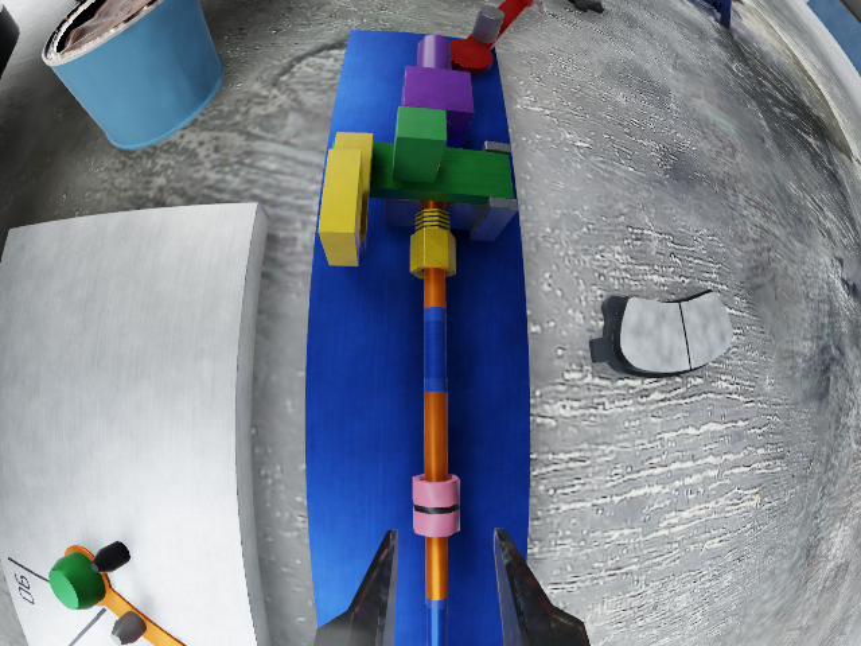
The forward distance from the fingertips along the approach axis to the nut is 0.071 m.
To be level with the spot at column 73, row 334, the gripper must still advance 0.056 m.
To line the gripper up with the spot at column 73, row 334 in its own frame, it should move 0.185 m to the left and 0.032 m up.
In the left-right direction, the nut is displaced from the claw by 0.002 m to the left.
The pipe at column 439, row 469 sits 0.037 m from the gripper's fingertips.
